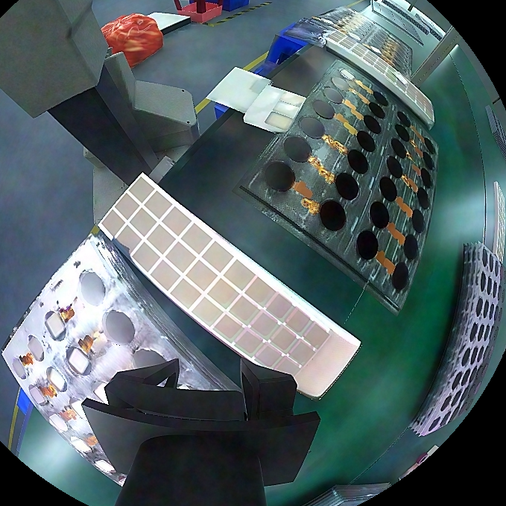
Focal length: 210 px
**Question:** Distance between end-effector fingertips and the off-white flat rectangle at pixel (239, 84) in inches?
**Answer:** From the end effector fingertips to the off-white flat rectangle at pixel (239, 84) it is 14.2 in.

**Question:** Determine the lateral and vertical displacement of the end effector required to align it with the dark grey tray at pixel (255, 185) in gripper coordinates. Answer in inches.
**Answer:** To line the gripper up with the dark grey tray at pixel (255, 185) in its own frame, it should move 2.1 in right and 7.0 in up.

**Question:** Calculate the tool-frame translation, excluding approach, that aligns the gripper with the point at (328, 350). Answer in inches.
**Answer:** The in-plane displacement from the gripper axis to the point at (328, 350) amounts to 5.9 in right and 1.6 in down.

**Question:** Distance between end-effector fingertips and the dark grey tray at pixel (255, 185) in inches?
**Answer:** From the end effector fingertips to the dark grey tray at pixel (255, 185) it is 8.2 in.

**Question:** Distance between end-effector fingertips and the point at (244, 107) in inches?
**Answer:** From the end effector fingertips to the point at (244, 107) it is 12.2 in.

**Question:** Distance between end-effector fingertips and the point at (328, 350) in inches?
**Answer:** From the end effector fingertips to the point at (328, 350) it is 6.7 in.

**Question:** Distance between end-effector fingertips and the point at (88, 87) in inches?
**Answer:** From the end effector fingertips to the point at (88, 87) it is 17.1 in.

